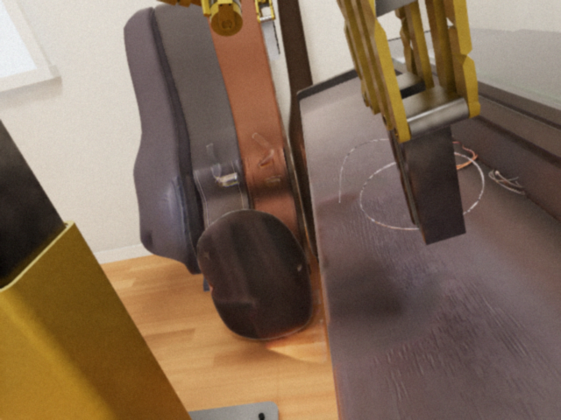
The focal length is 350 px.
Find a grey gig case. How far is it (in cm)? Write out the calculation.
Location: (154, 102)
Edge pixels: (130, 17), (171, 258)
Size in pixels = √((171 − 130)² + (258 − 17)²) = 244 px
Actual size ≈ 86.3 cm
Depth = focal length × actual size / size in pixels = 350 × 86.3 / 244 = 123.8 cm
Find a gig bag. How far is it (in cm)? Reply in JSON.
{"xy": [194, 198], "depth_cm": 130.2}
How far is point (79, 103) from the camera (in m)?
1.499
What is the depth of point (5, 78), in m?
1.393
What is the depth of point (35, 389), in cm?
46.5
